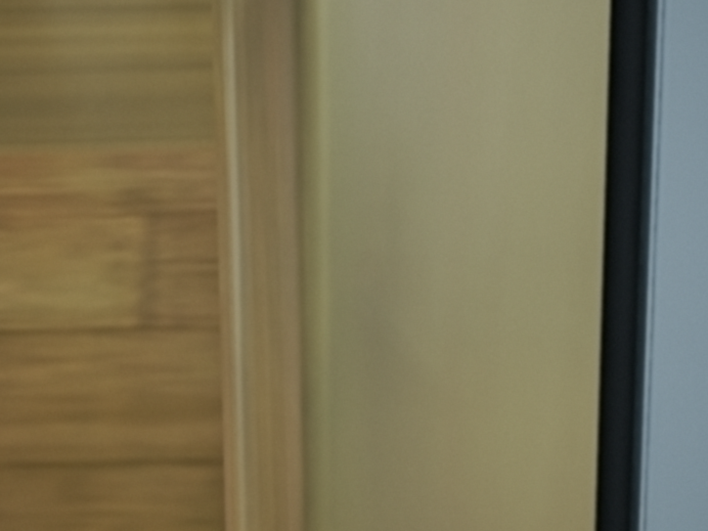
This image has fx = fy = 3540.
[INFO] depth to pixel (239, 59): 43.1 in
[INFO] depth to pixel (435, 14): 34.9 in
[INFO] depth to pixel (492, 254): 36.1 in
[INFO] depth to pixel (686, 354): 37.0 in
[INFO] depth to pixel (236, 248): 45.7 in
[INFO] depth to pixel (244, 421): 45.8 in
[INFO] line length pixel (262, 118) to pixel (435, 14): 5.5 in
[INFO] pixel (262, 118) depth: 40.0 in
